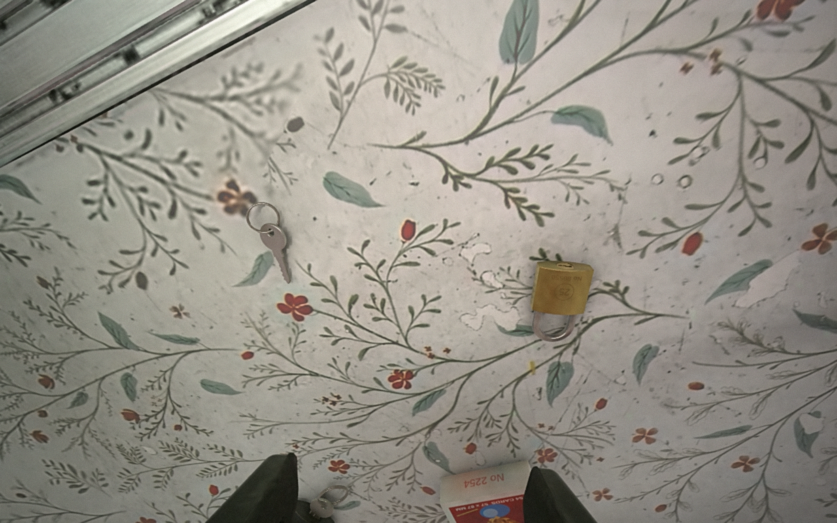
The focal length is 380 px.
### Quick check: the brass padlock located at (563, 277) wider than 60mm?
No.

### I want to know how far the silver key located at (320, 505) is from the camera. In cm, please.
Around 26.1cm.

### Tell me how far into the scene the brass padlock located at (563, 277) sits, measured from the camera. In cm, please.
Around 17.5cm.

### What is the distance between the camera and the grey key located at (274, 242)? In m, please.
Around 0.190m.

